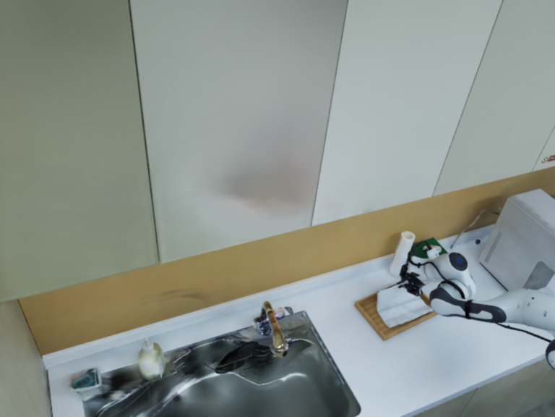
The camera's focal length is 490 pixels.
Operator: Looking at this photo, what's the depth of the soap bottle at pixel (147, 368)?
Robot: 1.64 m.
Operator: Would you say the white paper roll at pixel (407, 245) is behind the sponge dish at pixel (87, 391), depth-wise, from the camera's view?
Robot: Yes.
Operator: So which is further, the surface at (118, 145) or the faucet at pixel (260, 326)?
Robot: The faucet at pixel (260, 326).
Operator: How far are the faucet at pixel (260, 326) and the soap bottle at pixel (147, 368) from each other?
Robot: 0.42 m.
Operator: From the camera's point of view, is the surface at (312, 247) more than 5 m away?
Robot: No.
